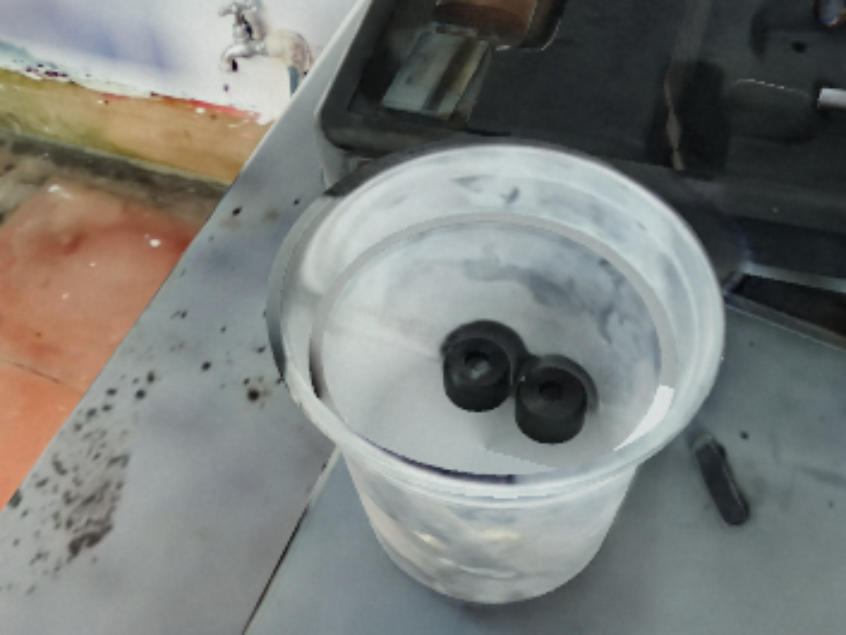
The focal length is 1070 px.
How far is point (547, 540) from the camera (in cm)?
29.5
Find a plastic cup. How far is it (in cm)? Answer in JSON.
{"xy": [573, 293], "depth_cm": 33.2}
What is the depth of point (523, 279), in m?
0.341
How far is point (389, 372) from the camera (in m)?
0.357
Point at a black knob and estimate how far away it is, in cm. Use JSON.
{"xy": [550, 420], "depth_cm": 33.4}
